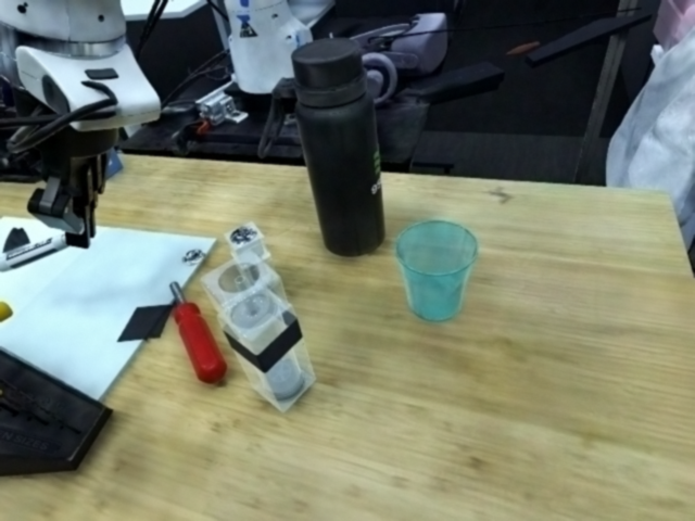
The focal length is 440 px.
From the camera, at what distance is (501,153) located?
6.708 feet

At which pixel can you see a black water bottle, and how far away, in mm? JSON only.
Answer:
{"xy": [353, 206], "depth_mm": 493}

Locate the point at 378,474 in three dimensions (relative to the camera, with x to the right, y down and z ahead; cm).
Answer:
(2.5, 17.3, 35.7)

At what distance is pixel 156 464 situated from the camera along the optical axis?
387 mm

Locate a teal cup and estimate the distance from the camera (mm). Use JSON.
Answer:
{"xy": [436, 262], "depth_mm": 479}

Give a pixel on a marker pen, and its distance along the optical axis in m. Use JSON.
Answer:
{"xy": [9, 259], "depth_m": 0.484}

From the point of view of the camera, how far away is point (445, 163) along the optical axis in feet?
6.090

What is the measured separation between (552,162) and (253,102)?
1491mm

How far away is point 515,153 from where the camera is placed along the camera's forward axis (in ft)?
6.659

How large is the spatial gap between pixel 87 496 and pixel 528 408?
38.1 cm

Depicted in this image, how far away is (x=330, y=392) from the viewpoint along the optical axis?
416 mm

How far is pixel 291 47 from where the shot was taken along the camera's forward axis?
0.814 m

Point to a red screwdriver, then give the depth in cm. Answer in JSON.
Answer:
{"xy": [203, 358], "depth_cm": 42.7}

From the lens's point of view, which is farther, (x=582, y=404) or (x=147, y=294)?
(x=147, y=294)

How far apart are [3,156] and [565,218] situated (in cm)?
92.4

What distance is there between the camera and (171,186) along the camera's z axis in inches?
28.65

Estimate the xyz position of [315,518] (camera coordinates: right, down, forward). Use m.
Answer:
(-0.025, 0.198, 0.339)

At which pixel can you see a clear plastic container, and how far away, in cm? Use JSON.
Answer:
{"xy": [266, 312], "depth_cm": 33.0}

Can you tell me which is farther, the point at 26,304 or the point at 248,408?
the point at 26,304

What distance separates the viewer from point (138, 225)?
2.157ft

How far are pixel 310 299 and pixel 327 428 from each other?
15.7 cm

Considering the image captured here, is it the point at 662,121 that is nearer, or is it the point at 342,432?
the point at 342,432
